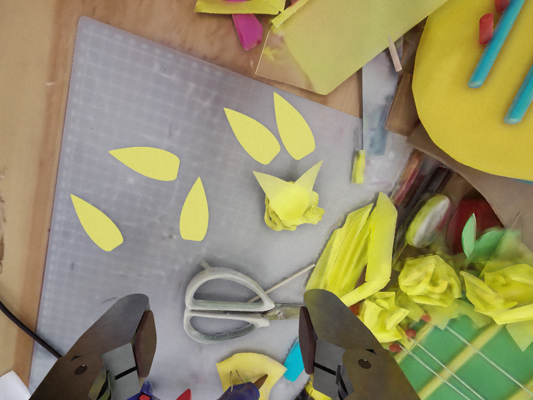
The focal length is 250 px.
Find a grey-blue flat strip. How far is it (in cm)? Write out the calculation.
Pixel: (373, 97)
Edge pixels: (362, 101), (392, 101)
Span in the image = 392 − 362 = 30 px
Real span ≈ 2.7 cm
Depth = focal length × real span / span in the image = 250 × 2.7 / 30 = 22.5 cm
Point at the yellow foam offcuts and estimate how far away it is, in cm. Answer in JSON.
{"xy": [202, 5], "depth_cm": 18.7}
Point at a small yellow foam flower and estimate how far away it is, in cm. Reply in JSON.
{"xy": [297, 195], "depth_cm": 20.6}
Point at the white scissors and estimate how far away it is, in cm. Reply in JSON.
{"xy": [224, 308], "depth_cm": 24.1}
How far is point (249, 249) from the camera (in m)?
0.246
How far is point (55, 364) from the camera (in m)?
0.112
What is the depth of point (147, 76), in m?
0.202
